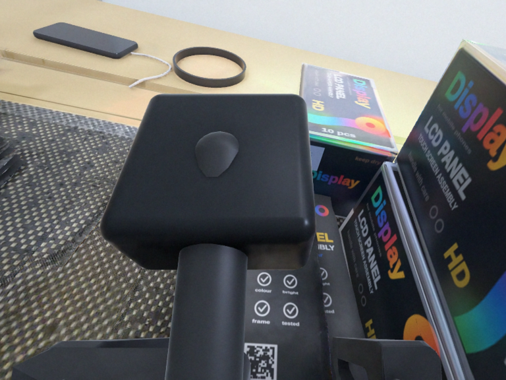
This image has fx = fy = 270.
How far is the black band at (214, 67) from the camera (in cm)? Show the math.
Actual size ≈ 13.6 cm
Endpoints: (173, 67), (246, 67)
Size in the image = 246 − 173 = 73 px
Depth = focal length × actual size ÷ size in the image = 270 × 13.6 ÷ 73 = 50.3 cm
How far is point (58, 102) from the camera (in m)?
0.37
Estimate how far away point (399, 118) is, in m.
0.55
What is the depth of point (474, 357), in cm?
12.3
